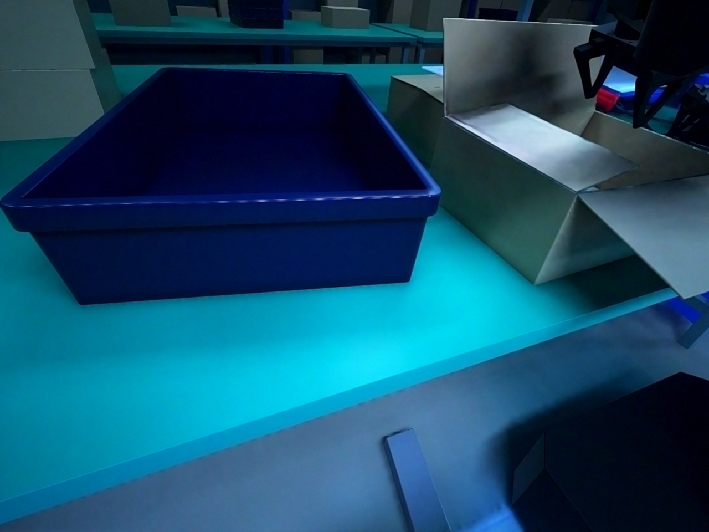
more remote of the spot at pixel <21, 301> and the dark blue crate seen at <335, 183> = the dark blue crate seen at <335, 183>
more remote of the spot at pixel <346, 206> and the spot at pixel <501, 373> = the spot at pixel <501, 373>
more remote of the spot at pixel <550, 360> and the spot at pixel <562, 44> = the spot at pixel <550, 360>
